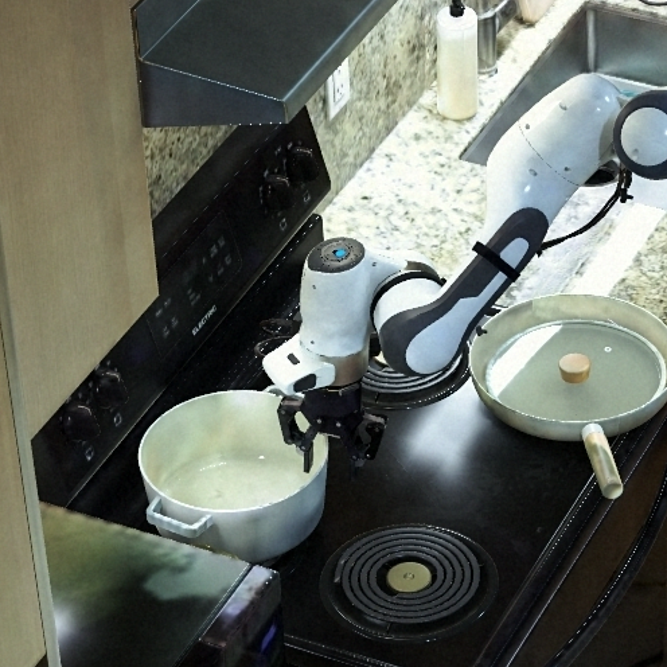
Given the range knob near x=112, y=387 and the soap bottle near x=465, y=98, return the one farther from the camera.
the soap bottle
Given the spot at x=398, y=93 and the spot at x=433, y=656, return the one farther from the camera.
the spot at x=398, y=93
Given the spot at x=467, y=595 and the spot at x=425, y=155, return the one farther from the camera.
the spot at x=425, y=155
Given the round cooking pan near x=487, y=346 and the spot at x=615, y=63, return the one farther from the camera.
the spot at x=615, y=63
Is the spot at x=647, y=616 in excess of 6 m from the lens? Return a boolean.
false
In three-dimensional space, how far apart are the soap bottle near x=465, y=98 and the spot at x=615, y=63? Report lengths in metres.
about 0.44 m
